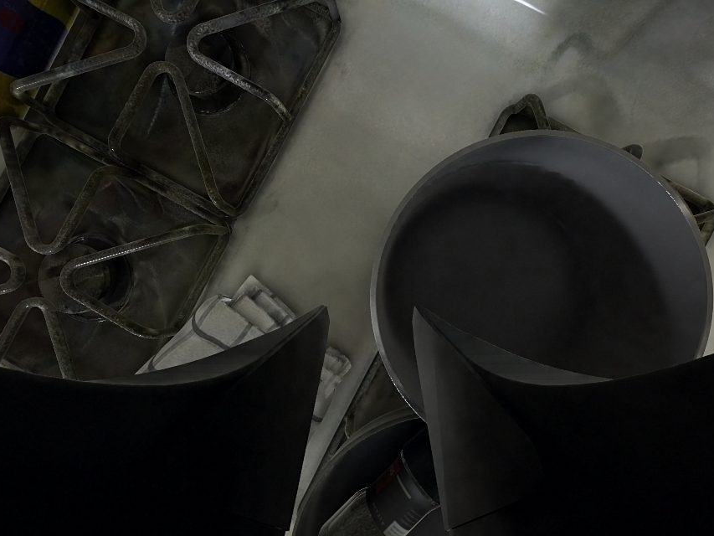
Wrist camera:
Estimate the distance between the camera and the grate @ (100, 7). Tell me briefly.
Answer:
The grate @ (100, 7) has a depth from the camera of 26.2cm.
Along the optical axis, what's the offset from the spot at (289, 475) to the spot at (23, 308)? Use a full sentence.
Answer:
The front-to-back separation from the spot at (289, 475) back to the spot at (23, 308) is 18.3cm.
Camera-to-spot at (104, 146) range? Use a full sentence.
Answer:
The distance between the camera and the spot at (104, 146) comes out to 29.3cm.
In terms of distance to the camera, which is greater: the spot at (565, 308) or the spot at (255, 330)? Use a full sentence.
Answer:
Of the spot at (565, 308) and the spot at (255, 330), the more remote from the camera is the spot at (255, 330).
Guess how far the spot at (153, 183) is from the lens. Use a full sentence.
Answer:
The estimated depth of the spot at (153, 183) from the camera is 28.7cm.
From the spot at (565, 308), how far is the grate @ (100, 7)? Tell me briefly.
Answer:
The spot at (565, 308) and the grate @ (100, 7) are 44.8cm apart.
